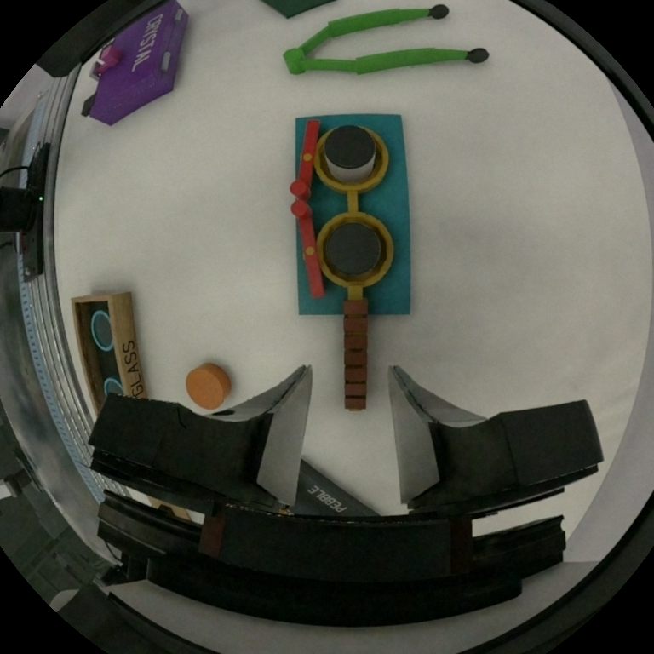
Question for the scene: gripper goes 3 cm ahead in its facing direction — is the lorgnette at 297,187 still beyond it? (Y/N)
Y

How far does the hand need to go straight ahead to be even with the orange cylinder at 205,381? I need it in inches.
0.3 in

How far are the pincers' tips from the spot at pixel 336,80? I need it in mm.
206 mm

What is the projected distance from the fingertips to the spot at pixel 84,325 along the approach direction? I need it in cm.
3.4 cm

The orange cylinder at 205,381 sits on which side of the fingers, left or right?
left

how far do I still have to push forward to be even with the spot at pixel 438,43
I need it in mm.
190 mm

